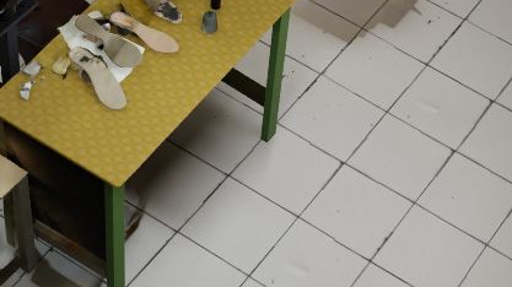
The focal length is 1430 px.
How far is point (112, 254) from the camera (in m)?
4.41
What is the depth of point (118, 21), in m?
4.44
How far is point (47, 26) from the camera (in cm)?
483.3
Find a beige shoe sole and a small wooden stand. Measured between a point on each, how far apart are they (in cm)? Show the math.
Beige shoe sole: pixel (77, 58), depth ≈ 430.5 cm
Small wooden stand: pixel (21, 193), depth ≈ 438.8 cm
Difference in the image plane ≈ 45.7 cm
Depth difference = 438.8 - 430.5 = 8.3 cm
Total distance = sqrt(difference in the image plane^2 + depth difference^2) = sqrt(45.7^2 + 8.3^2) = 46.4 cm
